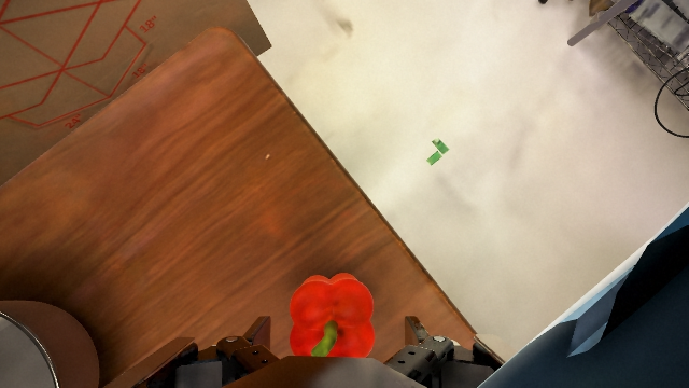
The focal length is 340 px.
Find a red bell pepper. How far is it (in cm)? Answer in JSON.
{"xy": [325, 333], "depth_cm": 16.2}
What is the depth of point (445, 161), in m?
1.001
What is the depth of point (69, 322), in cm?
20.9
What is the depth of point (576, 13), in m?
1.026
